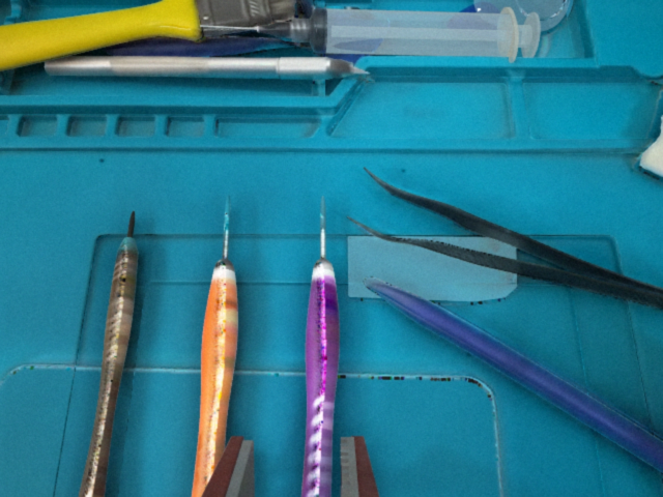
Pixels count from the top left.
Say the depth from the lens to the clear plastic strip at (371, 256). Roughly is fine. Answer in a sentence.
Along the camera's viewing axis, the clear plastic strip at (371, 256) is 0.23 m out.
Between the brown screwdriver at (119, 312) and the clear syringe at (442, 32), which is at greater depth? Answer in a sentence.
Comparing the brown screwdriver at (119, 312) with the clear syringe at (442, 32), the object at greater depth is the clear syringe.
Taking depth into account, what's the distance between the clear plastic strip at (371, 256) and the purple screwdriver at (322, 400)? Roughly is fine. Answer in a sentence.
The actual distance between the clear plastic strip at (371, 256) and the purple screwdriver at (322, 400) is close to 0.06 m.
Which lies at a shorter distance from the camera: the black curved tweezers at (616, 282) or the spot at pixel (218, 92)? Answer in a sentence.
The black curved tweezers at (616, 282) and the spot at pixel (218, 92) differ in depth, and the closer of them is the black curved tweezers at (616, 282).
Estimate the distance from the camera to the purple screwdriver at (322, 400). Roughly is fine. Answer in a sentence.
Along the camera's viewing axis, the purple screwdriver at (322, 400) is 0.20 m out.
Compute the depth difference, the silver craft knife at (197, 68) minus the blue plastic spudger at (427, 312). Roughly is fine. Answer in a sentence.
The offset in depth of the silver craft knife at (197, 68) relative to the blue plastic spudger at (427, 312) is 0.04 m.
